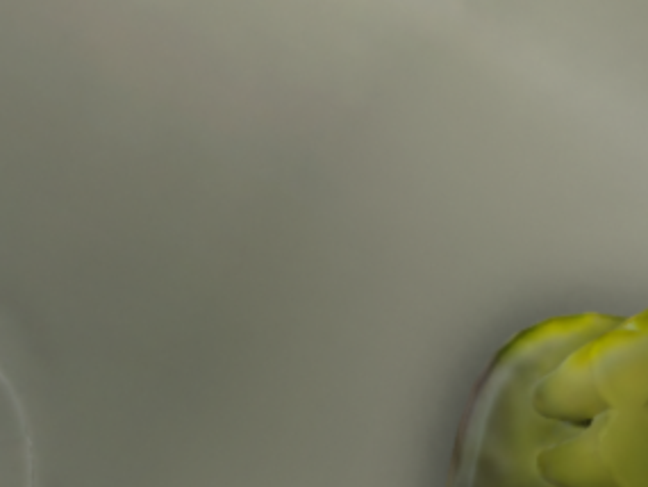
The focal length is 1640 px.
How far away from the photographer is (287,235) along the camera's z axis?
265 millimetres

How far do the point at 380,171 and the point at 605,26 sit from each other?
0.141ft

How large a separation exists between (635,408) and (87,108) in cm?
9.9

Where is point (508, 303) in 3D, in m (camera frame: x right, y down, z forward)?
(0.030, 0.010, 0.266)

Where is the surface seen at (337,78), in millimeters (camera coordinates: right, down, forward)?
(2, -27, 268)

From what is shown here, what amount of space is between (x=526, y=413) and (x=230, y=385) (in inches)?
1.85

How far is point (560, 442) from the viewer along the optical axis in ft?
0.81

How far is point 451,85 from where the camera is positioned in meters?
0.27

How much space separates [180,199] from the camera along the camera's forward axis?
0.26 meters

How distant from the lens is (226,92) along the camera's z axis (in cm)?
26.6

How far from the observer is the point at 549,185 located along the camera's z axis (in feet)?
0.88

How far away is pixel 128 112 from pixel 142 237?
2.1 cm

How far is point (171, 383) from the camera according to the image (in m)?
0.26

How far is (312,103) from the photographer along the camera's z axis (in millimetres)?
267

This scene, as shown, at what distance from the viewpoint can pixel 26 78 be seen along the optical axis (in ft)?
0.86

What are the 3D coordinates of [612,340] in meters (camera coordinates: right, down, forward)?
(0.041, 0.014, 0.233)

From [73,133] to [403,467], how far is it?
2.97 inches
